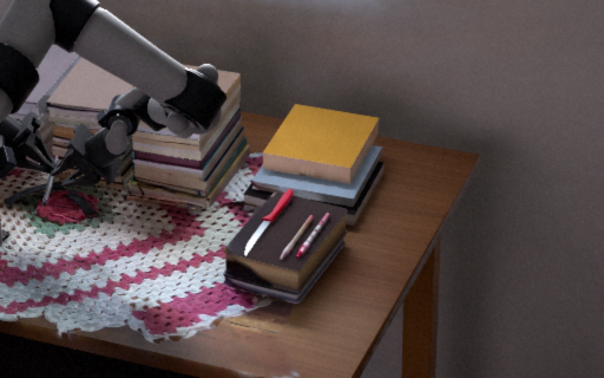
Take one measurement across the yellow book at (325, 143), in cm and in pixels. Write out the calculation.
Real span: about 17.8 cm
Edge pixels: (274, 135), (367, 151)
Apparent span = sqrt((367 - 274)^2 + (151 - 135)^2) = 94 px
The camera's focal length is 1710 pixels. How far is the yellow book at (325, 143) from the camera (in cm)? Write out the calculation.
Depth = focal length * real span / apparent span = 1710 * 17.8 / 94 = 323.8 cm
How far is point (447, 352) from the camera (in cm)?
379.8
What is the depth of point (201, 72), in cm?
259.1
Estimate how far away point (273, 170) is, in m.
3.188
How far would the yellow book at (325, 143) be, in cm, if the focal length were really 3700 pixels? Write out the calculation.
Depth = focal length * real span / apparent span = 3700 * 17.8 / 94 = 700.6 cm
